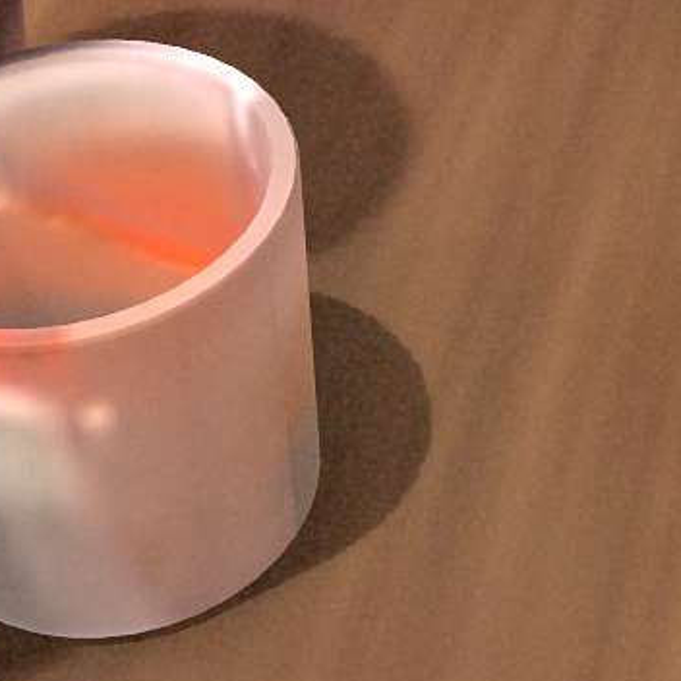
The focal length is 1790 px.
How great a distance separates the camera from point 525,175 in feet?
1.080

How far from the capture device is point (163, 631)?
10.14 inches

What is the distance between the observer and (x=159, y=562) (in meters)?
0.246

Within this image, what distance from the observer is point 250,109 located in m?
0.248

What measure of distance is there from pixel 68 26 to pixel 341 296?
0.344ft

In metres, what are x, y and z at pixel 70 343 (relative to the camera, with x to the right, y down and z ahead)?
(-0.032, 0.000, 0.215)

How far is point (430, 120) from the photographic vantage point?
34.3cm

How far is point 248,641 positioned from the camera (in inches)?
10.06

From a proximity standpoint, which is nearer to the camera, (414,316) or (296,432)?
(296,432)

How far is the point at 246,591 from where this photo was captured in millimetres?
262

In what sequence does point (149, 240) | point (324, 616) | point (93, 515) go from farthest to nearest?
point (149, 240) → point (324, 616) → point (93, 515)

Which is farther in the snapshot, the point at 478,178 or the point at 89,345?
the point at 478,178

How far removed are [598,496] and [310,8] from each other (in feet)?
0.474

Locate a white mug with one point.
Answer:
(140, 459)

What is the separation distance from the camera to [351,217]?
323mm

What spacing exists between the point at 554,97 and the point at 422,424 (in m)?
0.090

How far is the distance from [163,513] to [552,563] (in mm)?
60

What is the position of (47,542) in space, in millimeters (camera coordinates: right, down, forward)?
(-40, 27, 240)
